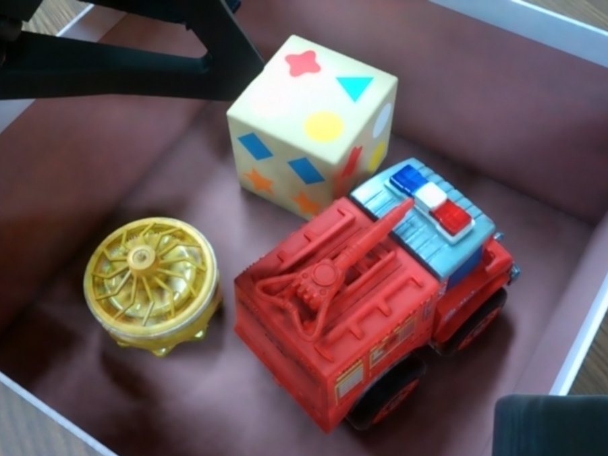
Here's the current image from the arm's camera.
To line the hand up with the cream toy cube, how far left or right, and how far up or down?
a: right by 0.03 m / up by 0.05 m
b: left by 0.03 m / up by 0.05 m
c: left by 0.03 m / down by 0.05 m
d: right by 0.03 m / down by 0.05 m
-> a: right by 0.03 m / up by 0.05 m
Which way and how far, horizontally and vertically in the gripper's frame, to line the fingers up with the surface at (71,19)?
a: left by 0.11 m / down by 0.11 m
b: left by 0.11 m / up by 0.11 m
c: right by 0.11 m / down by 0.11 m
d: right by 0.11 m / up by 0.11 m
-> b: left by 0.11 m / up by 0.11 m
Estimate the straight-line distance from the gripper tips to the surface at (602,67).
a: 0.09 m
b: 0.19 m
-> b: 0.19 m
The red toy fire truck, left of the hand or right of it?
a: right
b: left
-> a: right
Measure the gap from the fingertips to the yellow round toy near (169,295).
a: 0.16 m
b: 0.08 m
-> a: 0.16 m
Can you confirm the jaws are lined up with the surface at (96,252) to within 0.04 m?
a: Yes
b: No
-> b: No
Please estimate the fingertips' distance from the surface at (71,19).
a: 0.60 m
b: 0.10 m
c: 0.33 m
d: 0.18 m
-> c: 0.33 m
